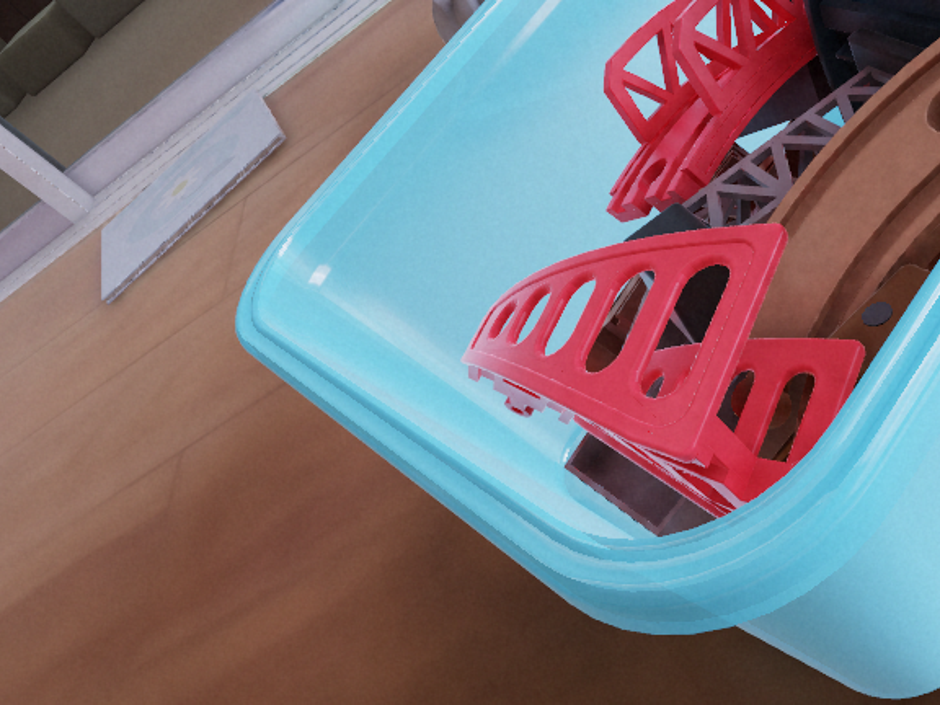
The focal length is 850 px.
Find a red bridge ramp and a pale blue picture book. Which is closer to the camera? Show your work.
Red bridge ramp: at (681, 454), depth ≈ 14.4 cm
Pale blue picture book: at (167, 196), depth ≈ 87.0 cm
Depths: 14.4 < 87.0
Closer to the camera: red bridge ramp
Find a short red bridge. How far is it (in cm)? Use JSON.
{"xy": [699, 124], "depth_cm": 27.3}
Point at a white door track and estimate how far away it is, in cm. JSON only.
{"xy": [332, 23], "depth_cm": 94.7}
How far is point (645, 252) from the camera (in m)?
0.184
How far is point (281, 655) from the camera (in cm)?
37.3
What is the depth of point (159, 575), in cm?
46.7
